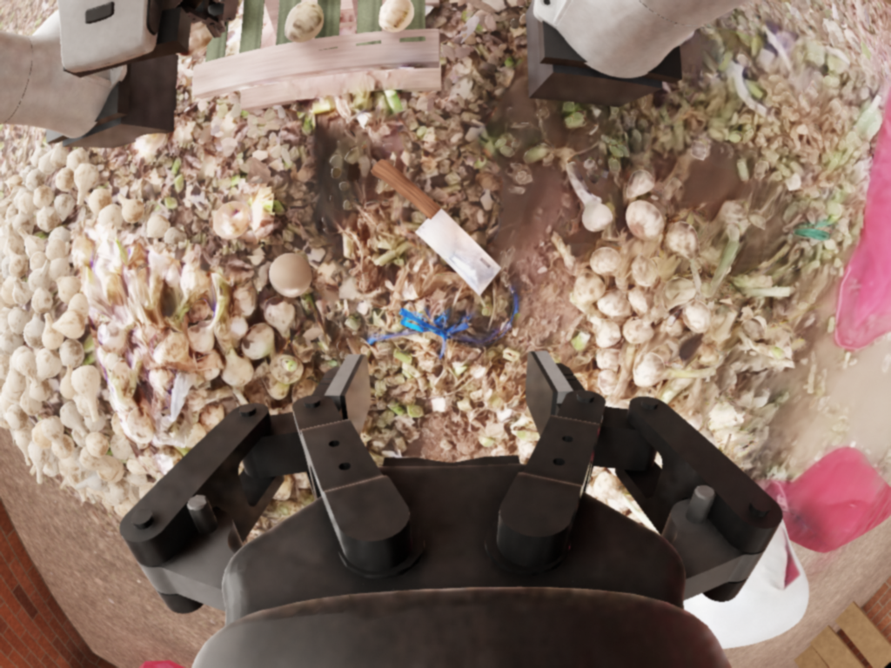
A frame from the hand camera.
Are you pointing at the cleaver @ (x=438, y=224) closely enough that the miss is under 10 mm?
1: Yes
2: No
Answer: 2
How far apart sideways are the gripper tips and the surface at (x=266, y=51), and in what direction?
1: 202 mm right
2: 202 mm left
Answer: 2
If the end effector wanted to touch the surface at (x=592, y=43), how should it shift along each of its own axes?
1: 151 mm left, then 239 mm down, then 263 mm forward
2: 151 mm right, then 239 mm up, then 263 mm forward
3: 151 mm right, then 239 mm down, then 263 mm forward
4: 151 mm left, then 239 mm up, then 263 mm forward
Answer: 2
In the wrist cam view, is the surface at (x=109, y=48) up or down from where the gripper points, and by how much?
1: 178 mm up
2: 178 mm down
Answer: 1
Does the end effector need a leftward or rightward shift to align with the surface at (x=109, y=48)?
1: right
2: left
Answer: 2
